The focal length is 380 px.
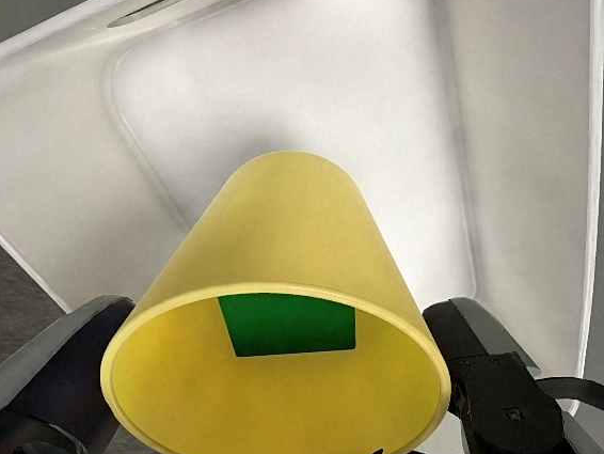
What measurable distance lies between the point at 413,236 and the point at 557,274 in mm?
93

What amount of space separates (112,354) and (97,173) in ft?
0.455

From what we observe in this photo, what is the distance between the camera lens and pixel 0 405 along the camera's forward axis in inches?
2.99

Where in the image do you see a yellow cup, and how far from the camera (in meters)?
(329,418), 0.118 meters

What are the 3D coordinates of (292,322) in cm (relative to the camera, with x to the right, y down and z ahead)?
(-0.3, 2.8, 11.3)

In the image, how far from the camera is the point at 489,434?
0.071 metres

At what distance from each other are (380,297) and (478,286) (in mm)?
236

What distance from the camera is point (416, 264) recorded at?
0.868ft

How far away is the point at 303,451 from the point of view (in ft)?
0.371

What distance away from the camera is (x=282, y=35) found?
0.185 meters

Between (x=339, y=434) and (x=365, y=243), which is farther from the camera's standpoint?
(x=339, y=434)

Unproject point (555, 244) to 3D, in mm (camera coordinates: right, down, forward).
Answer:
(109, 7, 162)

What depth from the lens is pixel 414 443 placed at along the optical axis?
95 mm

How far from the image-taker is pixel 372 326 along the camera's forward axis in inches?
4.92

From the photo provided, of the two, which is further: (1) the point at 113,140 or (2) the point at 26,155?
(1) the point at 113,140

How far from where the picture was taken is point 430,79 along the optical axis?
0.196 meters

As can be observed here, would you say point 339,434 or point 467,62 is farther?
point 467,62

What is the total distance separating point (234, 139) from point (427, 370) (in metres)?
0.165
